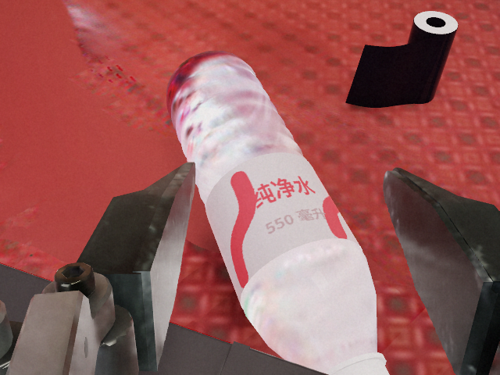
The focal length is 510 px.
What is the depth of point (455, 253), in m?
0.088
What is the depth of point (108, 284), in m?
0.072
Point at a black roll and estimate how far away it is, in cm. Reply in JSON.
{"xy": [421, 55], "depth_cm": 33.8}
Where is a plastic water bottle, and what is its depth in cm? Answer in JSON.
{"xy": [325, 326], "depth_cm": 20.3}
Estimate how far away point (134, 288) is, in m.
0.079
